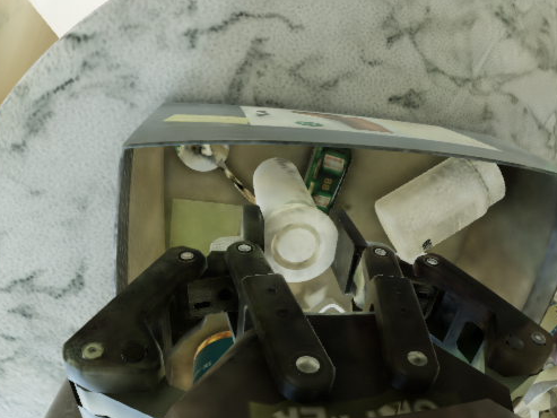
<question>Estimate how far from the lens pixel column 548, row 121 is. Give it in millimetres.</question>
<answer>299 millimetres</answer>
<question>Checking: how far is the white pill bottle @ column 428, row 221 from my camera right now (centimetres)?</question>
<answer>26.0 centimetres</answer>
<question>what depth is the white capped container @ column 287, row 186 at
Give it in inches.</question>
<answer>7.2 inches</answer>
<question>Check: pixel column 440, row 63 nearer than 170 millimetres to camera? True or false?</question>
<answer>False</answer>
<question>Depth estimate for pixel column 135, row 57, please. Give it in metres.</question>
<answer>0.240 metres</answer>
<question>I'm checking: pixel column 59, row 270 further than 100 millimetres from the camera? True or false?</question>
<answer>True</answer>
